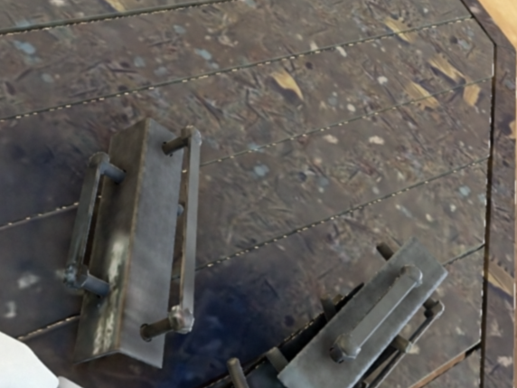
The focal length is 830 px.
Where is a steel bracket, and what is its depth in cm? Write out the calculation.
Location: (132, 273)
Edges: (71, 239), (195, 244)
Size in pixels = √((195 − 71)² + (244 − 239)²) = 124 px
Physical size ≈ 6.7 cm
Depth = focal length × physical size ÷ size in pixels = 830 × 6.7 ÷ 124 = 44.8 cm
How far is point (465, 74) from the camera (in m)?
0.765
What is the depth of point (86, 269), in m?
0.434
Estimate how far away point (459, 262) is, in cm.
62.1
